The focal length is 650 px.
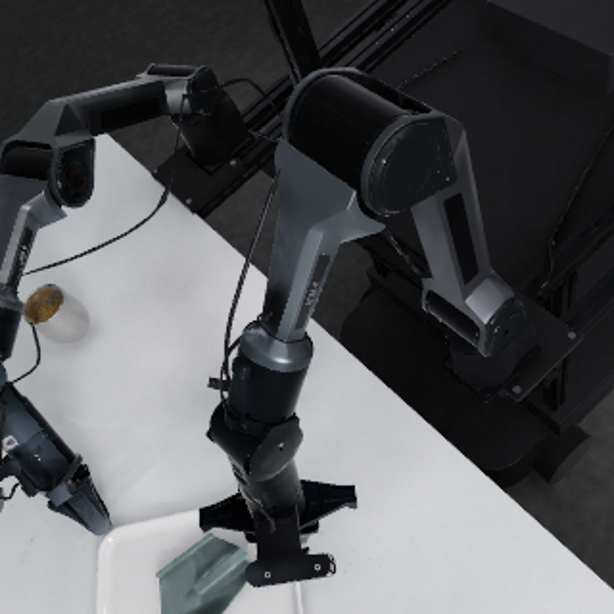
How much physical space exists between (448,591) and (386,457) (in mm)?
173

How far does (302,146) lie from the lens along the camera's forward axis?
454 mm

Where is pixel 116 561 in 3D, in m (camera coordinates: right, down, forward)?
(-0.240, 0.322, 0.802)

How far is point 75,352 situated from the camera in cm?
101.2

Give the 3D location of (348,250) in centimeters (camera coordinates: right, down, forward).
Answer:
(12.4, -15.4, 192.2)

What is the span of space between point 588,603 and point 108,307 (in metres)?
0.787

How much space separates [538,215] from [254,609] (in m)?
0.636

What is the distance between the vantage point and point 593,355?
1.268 m

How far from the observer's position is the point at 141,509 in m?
0.834

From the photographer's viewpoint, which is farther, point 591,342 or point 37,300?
point 591,342

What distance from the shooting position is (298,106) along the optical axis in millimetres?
448

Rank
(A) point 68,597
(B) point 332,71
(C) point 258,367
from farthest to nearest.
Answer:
1. (A) point 68,597
2. (C) point 258,367
3. (B) point 332,71

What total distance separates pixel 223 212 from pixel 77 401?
1.277 metres

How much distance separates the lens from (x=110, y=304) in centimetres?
104.2

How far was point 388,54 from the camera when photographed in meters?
1.173

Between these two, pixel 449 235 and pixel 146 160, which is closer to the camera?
pixel 449 235

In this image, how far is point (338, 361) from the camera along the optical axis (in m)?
0.858

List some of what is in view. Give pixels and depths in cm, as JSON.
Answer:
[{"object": "whitish cup", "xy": [60, 330], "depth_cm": 97.2}, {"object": "white tray", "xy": [131, 570], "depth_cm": 78.9}, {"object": "dark green scoop", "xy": [217, 576], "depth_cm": 73.5}]
